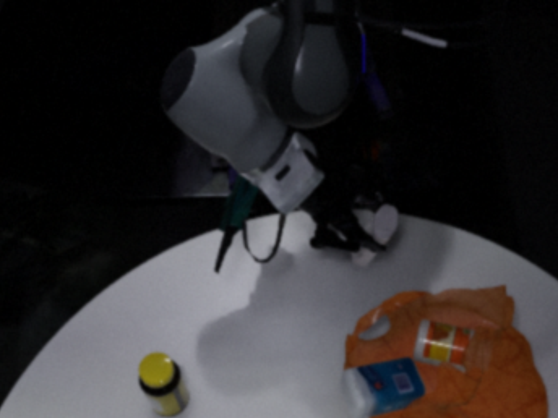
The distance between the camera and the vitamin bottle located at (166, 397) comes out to 1.2 meters.
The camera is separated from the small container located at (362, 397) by 1.2 meters.
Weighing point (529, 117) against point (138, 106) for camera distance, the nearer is point (138, 106).
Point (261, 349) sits 1.3 meters from the camera.
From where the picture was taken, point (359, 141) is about 1.6 meters away.
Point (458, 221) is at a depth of 2.6 meters.
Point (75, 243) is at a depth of 2.6 meters.
